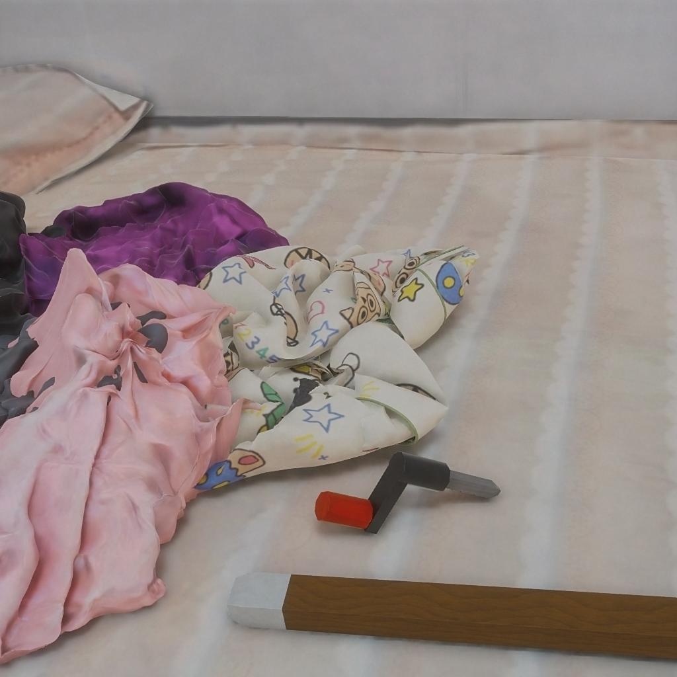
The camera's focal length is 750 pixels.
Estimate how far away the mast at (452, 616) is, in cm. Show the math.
True span ≈ 2.7 cm
Endpoints: (451, 641), (454, 583)
Apparent span = √((454 − 451)² + (641 − 583)²) = 58 px
Distance from the camera = focal length × true span / apparent span = 750 × 2.7 / 58 = 34.9 cm
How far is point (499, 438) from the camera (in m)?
0.496
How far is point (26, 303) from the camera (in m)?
0.576
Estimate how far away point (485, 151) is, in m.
0.984
